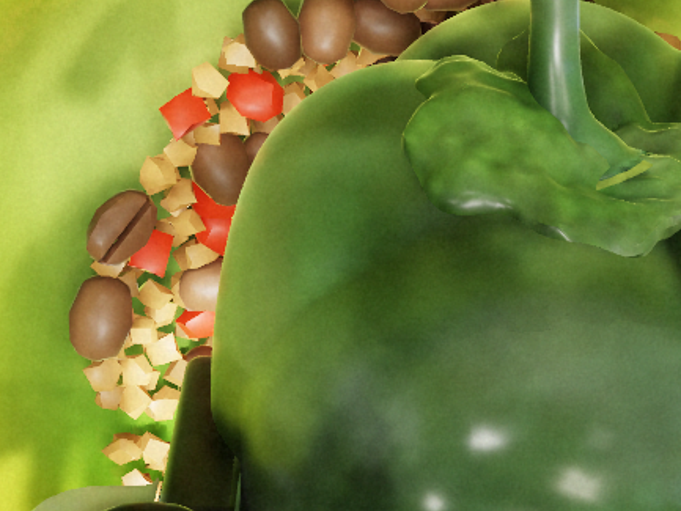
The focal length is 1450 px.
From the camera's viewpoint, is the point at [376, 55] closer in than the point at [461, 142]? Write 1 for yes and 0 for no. 0
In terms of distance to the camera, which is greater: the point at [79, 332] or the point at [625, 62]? The point at [79, 332]
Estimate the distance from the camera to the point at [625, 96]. 147 mm
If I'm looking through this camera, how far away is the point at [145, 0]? 180 mm
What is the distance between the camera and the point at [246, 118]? 196 mm
